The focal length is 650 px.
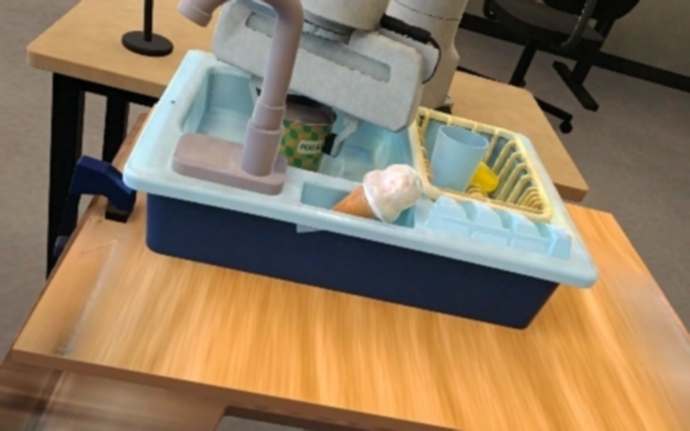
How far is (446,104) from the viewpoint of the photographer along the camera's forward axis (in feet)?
3.307

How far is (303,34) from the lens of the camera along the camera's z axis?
57.9cm

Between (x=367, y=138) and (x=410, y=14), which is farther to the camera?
(x=410, y=14)

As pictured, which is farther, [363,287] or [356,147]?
[356,147]

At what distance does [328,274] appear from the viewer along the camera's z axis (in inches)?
21.53

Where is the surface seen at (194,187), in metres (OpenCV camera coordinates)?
(-0.112, -0.021, 0.484)

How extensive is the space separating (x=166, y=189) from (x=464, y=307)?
0.892 ft

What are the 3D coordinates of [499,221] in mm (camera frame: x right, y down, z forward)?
(127, 5, 533)

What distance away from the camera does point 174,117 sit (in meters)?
0.561

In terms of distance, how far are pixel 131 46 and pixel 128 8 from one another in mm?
173

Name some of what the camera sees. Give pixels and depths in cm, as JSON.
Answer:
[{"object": "gray faucet spout", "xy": [282, 74], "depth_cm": 45.6}, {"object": "blue clamp", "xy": [119, 210], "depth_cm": 55.6}, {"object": "toy ice cream cone", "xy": [387, 183], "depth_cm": 50.4}]

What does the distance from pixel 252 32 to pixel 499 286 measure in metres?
0.314

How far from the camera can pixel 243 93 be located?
0.699 meters

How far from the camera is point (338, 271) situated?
54.5cm

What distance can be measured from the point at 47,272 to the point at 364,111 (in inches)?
29.15

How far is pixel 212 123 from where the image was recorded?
0.689m

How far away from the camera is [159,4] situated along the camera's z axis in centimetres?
109.3

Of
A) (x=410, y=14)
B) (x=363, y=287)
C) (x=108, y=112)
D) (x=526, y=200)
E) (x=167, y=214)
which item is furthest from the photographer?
(x=108, y=112)
